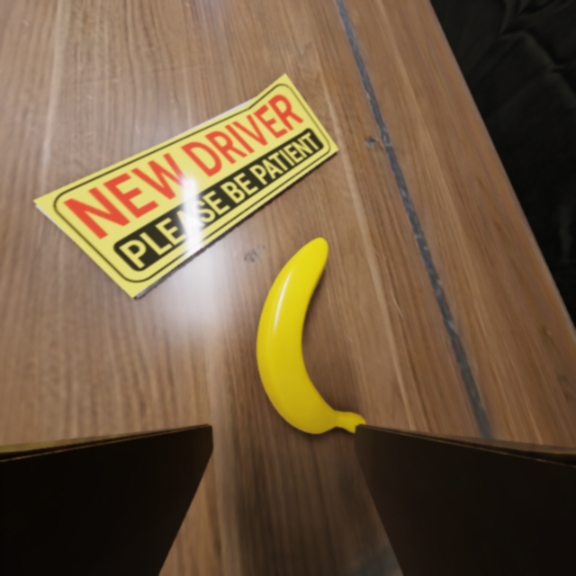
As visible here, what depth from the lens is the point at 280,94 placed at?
20.1 centimetres

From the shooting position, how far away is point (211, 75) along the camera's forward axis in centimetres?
19.8

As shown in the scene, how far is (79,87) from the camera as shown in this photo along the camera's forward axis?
6.21 inches

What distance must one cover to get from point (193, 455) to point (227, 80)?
329mm

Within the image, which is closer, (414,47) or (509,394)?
(509,394)

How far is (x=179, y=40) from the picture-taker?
0.197 m

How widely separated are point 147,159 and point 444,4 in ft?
2.325

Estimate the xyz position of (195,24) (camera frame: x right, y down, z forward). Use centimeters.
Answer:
(-10.9, -31.1, 20.8)

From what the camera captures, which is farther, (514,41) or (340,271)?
(514,41)

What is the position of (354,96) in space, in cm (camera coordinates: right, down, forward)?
(9.6, -27.7, 25.4)

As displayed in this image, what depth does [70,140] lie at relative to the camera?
0.147 m

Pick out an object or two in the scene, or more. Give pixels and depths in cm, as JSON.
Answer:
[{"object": "bumper sticker", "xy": [117, 230], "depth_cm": 13.8}, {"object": "yellow banana", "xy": [291, 301], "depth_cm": 12.9}]

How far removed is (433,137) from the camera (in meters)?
0.284

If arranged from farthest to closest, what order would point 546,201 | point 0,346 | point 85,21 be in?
point 546,201 > point 85,21 > point 0,346

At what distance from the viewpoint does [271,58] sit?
0.747ft

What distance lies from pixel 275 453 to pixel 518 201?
545 mm

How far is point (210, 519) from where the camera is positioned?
119 millimetres

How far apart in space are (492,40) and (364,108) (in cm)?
32.6
